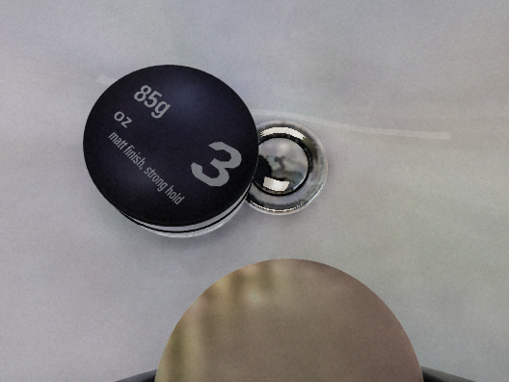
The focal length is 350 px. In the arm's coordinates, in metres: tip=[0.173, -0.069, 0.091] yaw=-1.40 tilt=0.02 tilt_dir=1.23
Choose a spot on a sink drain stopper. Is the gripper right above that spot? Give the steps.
Sink drain stopper: pixel (287, 163)
Where the gripper would land: (288, 366)
Error right in the picture ≈ 0.000 m
Error up in the picture ≈ 0.094 m
Picture right, in the arm's axes = (cos(yaw), sin(yaw)) = (cos(-1.40), sin(-1.40)) = (0.170, -0.985)
Picture up, in the arm's axes = (-sin(yaw), cos(yaw)) = (0.985, 0.170)
Move = error right · picture right + error up · picture up = 0.000 · (0.170, -0.985) + 0.094 · (0.985, 0.170) = (0.093, 0.016) m
New position = tip + move = (0.173, -0.069) + (0.093, 0.016) = (0.266, -0.053) m
Distance to move = √(0.093² + 0.016²) = 0.094 m
Lined up (within 0.02 m)? 0.094 ≥ 0.02, so no
